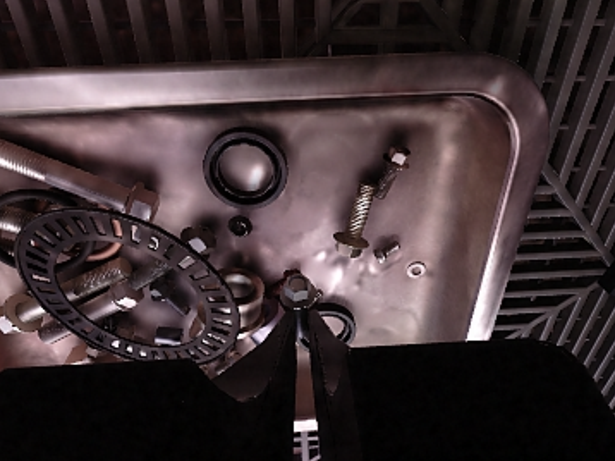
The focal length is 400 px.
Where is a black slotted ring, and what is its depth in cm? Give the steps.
Pixel: (21, 258)
Edges: (19, 232), (236, 341)
Apparent span = sqrt((236 - 19)^2 + (341 - 232)^2) = 243 px
Real span: about 9.4 cm
Distance from the camera = focal length * real span / apparent span = 400 * 9.4 / 243 = 15.5 cm
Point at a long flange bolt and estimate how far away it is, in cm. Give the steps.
Pixel: (14, 310)
Edges: (5, 302), (34, 331)
Apparent span = sqrt((34 - 5)^2 + (331 - 302)^2) = 41 px
Real span: about 1.8 cm
Distance from the camera = focal length * real span / apparent span = 400 * 1.8 / 41 = 17.6 cm
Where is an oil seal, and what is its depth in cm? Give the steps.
Pixel: (213, 160)
Edges: (215, 137), (276, 198)
Apparent span = sqrt((276 - 215)^2 + (198 - 137)^2) = 86 px
Real span: about 3.4 cm
Distance from the camera = focal length * real span / apparent span = 400 * 3.4 / 86 = 15.8 cm
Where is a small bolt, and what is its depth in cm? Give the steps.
Pixel: (399, 162)
Edges: (385, 195), (400, 144)
Apparent span = sqrt((400 - 385)^2 + (195 - 144)^2) = 53 px
Real span: about 2.2 cm
Distance from the camera = focal length * real span / apparent span = 400 * 2.2 / 53 = 16.6 cm
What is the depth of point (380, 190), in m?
0.17
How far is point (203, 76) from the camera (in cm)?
11.7
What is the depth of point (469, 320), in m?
0.19
